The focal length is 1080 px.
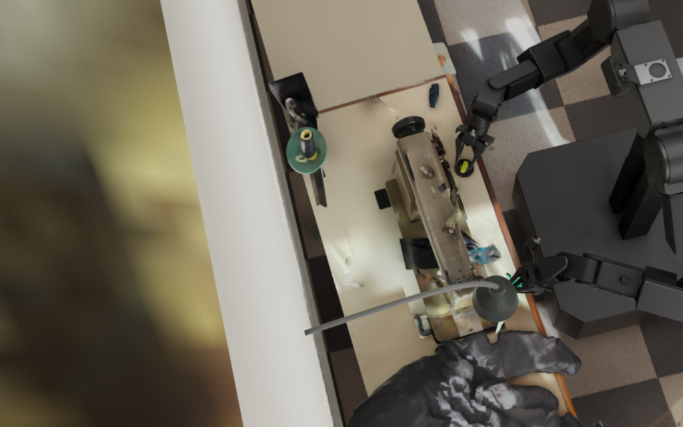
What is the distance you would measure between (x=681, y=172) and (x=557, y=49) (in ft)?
2.147

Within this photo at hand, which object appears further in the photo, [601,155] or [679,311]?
[601,155]

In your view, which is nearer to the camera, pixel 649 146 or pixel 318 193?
pixel 649 146

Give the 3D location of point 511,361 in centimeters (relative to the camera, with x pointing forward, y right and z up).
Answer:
(279.0, 43.9, -38.2)

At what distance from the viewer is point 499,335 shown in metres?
2.825

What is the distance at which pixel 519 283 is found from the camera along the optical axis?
2.824m

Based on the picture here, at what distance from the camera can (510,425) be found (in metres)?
2.686

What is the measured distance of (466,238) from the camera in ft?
9.601

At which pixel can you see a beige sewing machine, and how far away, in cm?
[414, 173], 277.6 cm

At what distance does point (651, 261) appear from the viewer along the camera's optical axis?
3.453 meters

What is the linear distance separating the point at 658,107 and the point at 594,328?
1169 millimetres

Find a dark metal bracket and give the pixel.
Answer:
(317, 191)

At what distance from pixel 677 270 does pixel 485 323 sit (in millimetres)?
911

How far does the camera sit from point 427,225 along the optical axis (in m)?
2.738

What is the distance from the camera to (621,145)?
3.605 metres

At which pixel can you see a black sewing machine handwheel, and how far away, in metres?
[405,127], 2.849 metres

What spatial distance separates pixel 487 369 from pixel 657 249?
977 millimetres

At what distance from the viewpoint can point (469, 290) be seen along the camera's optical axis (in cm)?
265.3

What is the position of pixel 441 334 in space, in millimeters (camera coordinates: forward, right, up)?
(2848, 264, -318)

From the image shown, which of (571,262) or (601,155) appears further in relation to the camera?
(601,155)
